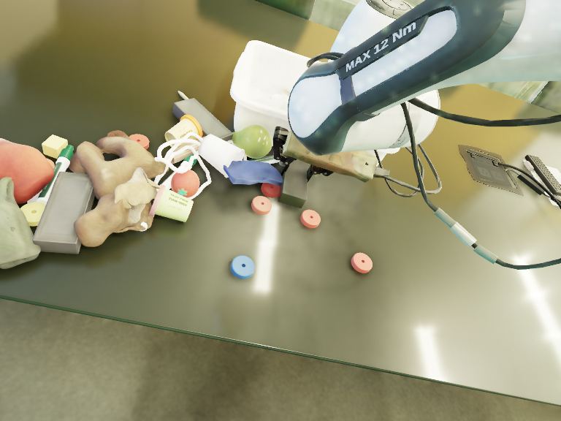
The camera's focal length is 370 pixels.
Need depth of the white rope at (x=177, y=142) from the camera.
about 61.0 cm

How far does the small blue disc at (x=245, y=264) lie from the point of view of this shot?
about 56.0 cm

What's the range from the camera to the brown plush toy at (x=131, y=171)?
about 55.4 cm

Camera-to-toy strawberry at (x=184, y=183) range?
about 58.6 cm

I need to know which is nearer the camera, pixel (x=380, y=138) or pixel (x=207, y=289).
pixel (x=380, y=138)

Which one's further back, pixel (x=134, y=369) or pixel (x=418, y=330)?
pixel (x=134, y=369)

